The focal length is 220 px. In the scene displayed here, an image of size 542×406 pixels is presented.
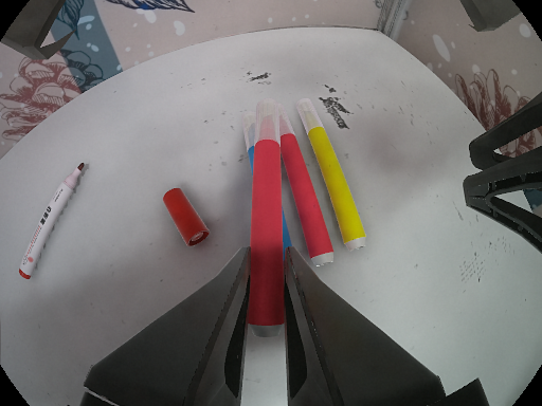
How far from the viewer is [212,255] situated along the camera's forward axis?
135mm

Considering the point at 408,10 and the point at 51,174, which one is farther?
the point at 408,10

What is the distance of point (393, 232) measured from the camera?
0.146 meters

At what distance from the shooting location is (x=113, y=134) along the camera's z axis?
176mm

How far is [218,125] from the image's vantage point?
180mm

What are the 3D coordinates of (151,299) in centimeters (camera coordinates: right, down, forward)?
(-7.9, 6.5, 12.0)

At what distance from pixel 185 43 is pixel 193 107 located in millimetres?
205

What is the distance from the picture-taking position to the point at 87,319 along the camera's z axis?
0.107m

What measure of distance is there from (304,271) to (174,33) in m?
0.388

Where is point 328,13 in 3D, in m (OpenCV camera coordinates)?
(0.118, -0.388, 0.313)

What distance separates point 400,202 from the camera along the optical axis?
0.156 meters

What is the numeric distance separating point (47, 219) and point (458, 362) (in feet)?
1.260

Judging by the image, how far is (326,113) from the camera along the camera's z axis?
192mm

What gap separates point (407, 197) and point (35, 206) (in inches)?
14.89

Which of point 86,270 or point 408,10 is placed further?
point 408,10

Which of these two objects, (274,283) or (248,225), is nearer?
(274,283)

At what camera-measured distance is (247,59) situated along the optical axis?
0.229 m

